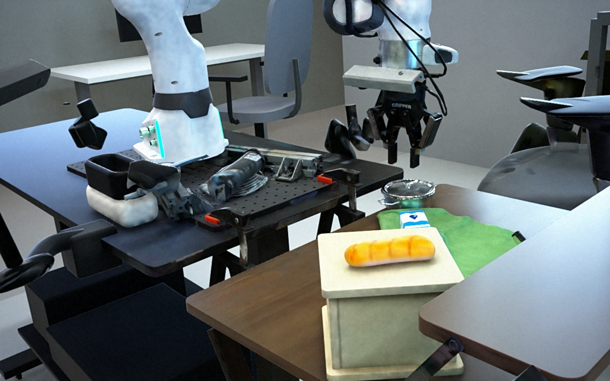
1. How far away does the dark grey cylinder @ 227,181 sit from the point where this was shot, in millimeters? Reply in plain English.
It's roughly 1115 mm from the lens.
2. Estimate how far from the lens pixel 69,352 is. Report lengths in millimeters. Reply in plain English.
Roughly 1549 mm from the viewpoint.
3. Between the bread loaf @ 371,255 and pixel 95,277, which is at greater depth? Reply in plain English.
Pixel 95,277 is the more distant one.
